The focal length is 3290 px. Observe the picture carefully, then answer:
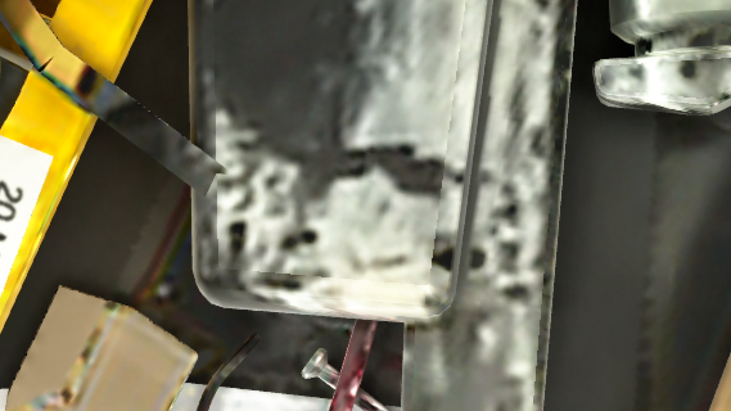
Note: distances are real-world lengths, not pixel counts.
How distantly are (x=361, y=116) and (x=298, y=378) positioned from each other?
64 millimetres

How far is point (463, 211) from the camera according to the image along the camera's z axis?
1.980 feet

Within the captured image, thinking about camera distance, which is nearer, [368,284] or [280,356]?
[368,284]

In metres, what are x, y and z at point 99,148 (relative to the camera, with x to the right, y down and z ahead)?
(-0.052, -0.011, 0.647)

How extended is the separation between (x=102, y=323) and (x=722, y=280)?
0.397ft

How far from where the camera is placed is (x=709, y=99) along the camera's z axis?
0.62 meters

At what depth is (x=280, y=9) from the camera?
1.987 feet

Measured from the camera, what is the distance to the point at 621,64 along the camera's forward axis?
62.5cm

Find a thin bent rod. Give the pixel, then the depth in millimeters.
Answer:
(211,393), 636 millimeters

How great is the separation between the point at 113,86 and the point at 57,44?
1.3 centimetres

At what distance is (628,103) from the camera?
2.068 ft

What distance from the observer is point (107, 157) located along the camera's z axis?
647 millimetres

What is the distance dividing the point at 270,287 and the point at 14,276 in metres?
0.05

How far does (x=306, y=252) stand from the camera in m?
0.60

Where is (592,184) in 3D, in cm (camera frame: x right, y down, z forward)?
(4.5, -0.4, 64.5)

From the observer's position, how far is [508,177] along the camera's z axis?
0.61 m

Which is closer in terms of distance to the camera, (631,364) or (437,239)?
(437,239)
